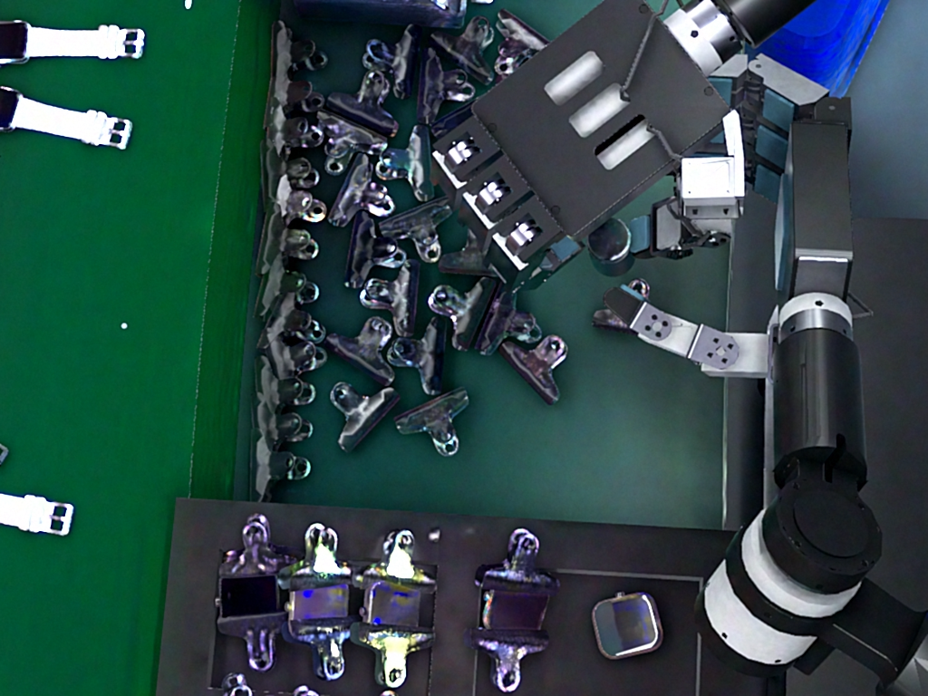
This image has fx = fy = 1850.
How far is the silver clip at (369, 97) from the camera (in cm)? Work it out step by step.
True span ≈ 4.1 cm
Endpoints: (359, 122), (381, 71)
Span in pixels = √((381 - 359)² + (122 - 71)²) = 56 px
Depth = focal length · true span / span in pixels = 1850 · 4.1 / 56 = 135.4 cm
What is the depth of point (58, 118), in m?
1.376
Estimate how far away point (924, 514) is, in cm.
164.2
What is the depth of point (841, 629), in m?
0.988
